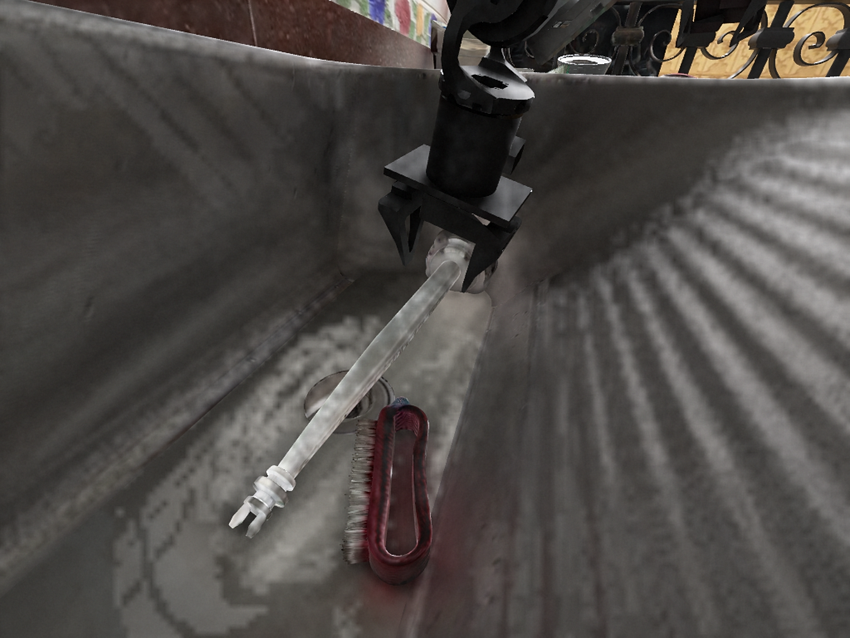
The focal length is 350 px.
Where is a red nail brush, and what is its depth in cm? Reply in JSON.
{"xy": [373, 532], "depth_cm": 16.5}
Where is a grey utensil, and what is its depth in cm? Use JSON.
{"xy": [453, 263], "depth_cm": 38.1}
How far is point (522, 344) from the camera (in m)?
0.285
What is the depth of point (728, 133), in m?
0.303
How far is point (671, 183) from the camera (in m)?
0.321
